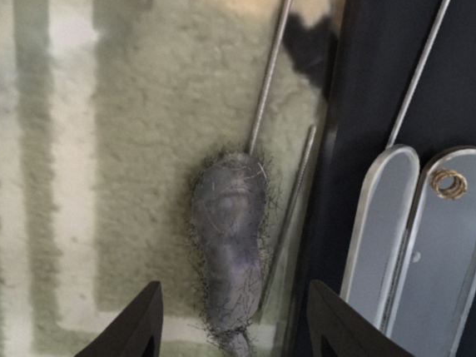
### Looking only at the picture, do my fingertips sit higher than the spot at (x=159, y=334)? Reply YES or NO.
YES.

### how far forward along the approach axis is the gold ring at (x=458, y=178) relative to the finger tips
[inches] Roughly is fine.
Around 1 inch.

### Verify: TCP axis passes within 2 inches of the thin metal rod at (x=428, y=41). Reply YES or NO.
NO.

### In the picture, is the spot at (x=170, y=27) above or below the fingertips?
The spot at (x=170, y=27) appears above the fingertips in the picture.

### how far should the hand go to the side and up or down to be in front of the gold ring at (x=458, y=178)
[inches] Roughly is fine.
3 inches right and 1 inch up.

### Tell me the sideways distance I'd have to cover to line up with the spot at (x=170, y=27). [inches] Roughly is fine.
1 inch left.

